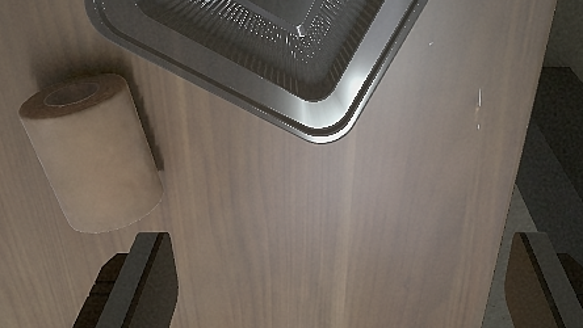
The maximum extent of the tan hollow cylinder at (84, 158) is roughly 9.2 cm.
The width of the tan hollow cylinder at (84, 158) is 5.8 cm.
